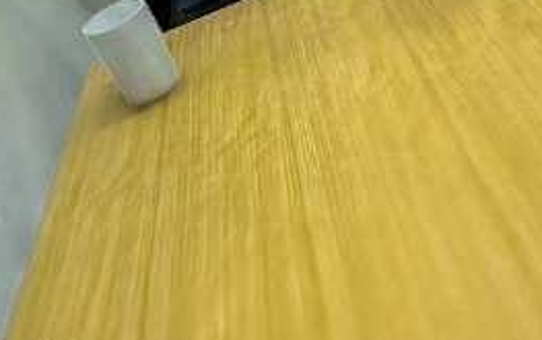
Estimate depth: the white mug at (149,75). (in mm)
Roughly 971 mm

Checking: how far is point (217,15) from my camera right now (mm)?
Roughly 1159 mm

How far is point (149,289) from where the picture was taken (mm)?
Roughly 689 mm

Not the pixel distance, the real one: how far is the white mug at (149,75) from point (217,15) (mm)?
Roughly 237 mm

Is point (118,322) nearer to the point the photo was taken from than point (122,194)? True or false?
True

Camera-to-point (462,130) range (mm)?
Roughly 688 mm

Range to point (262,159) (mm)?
Roughly 784 mm

